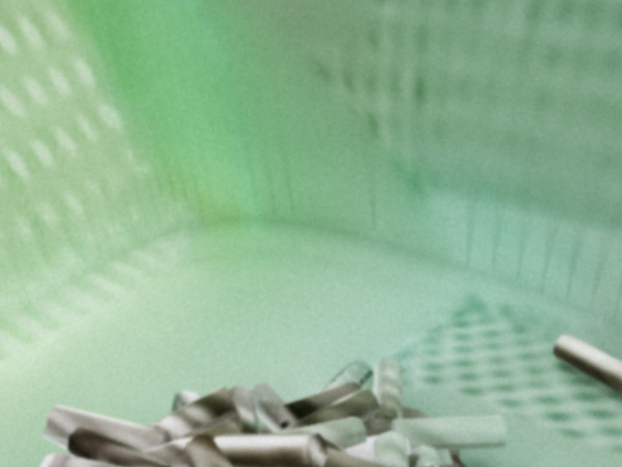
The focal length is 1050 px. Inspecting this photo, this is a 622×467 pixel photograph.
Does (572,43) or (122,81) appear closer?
(572,43)

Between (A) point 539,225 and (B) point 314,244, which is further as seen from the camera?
(B) point 314,244

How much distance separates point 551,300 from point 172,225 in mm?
92

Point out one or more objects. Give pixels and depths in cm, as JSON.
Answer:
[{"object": "single metal pin", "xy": [595, 361], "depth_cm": 18.3}]

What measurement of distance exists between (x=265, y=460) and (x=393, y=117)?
10.0 cm

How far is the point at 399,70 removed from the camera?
0.714 feet

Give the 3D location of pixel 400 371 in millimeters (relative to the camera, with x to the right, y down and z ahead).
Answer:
(16, 24, 182)

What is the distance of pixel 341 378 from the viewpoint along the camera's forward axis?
0.182 metres

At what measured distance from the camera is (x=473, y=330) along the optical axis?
0.206m

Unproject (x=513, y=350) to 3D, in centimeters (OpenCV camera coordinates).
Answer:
(3.8, 2.2, 19.8)

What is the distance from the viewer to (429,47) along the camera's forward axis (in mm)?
212

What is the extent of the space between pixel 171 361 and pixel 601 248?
3.37 inches

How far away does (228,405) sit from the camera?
16.1cm

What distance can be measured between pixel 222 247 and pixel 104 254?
0.028m

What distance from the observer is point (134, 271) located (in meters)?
0.239

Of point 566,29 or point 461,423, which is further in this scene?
point 566,29

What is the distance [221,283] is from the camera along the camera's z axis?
9.19 inches

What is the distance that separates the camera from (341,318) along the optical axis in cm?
21.5
